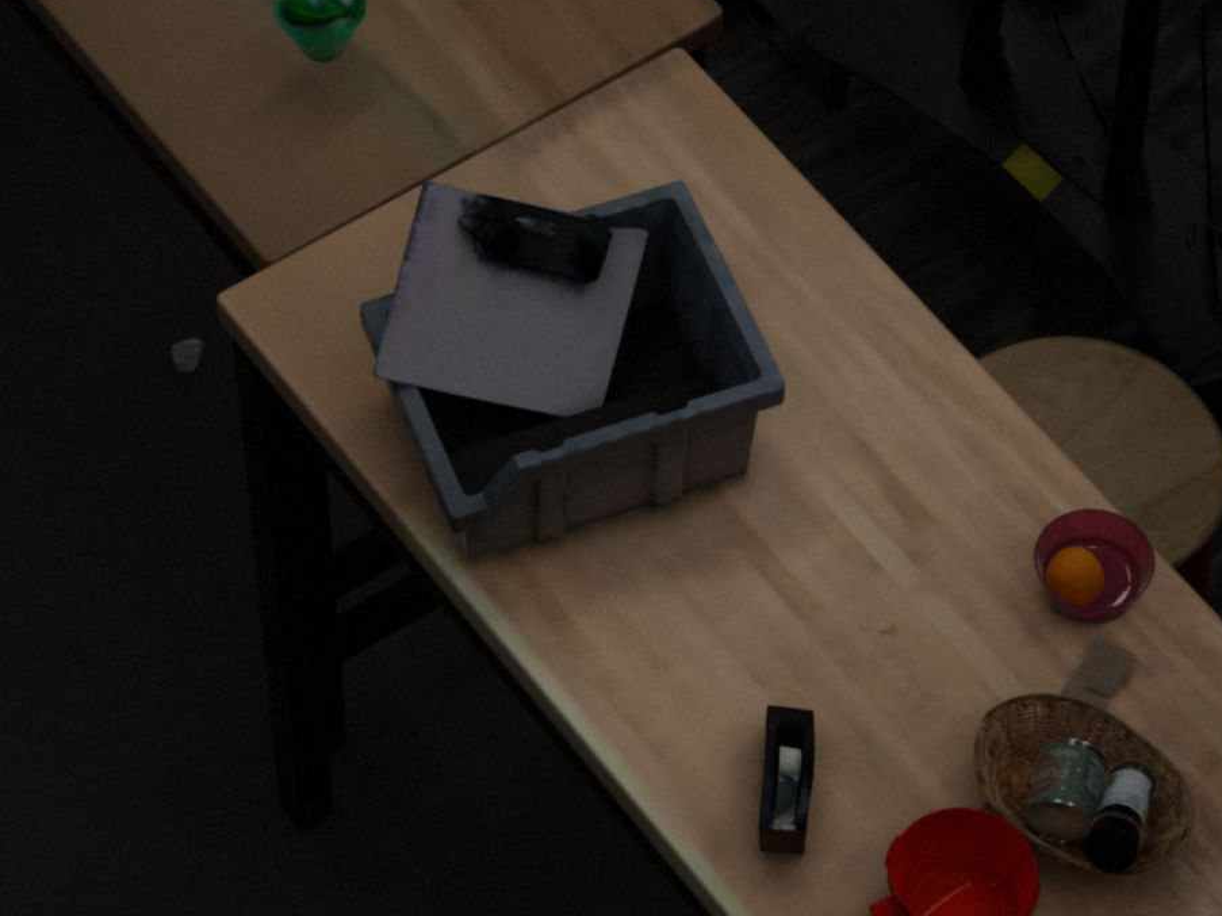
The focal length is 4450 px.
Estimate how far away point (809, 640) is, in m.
4.355
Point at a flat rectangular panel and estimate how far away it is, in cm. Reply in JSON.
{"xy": [546, 313], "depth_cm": 444.1}
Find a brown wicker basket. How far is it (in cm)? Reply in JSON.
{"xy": [1164, 850], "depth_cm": 418.2}
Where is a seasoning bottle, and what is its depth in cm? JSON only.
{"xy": [1126, 789], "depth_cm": 417.5}
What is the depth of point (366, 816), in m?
5.400
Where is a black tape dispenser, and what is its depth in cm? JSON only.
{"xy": [784, 738], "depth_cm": 424.5}
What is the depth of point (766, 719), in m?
4.235
